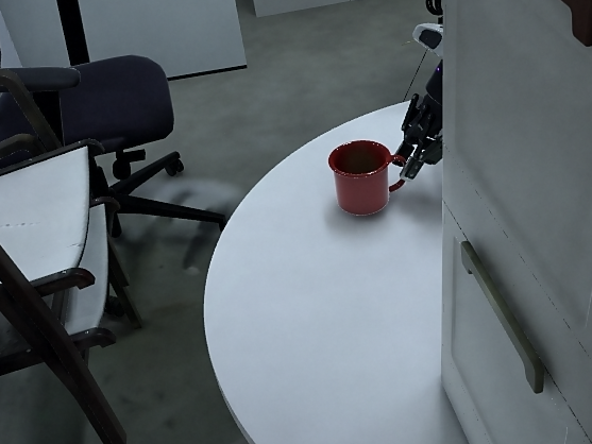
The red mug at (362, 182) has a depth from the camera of 1074 millimeters.
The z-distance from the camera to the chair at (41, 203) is 1573 millimeters.
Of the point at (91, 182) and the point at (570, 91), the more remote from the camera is the point at (91, 182).
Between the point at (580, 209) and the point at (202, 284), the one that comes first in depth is the point at (580, 209).
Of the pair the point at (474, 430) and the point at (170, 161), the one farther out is the point at (170, 161).
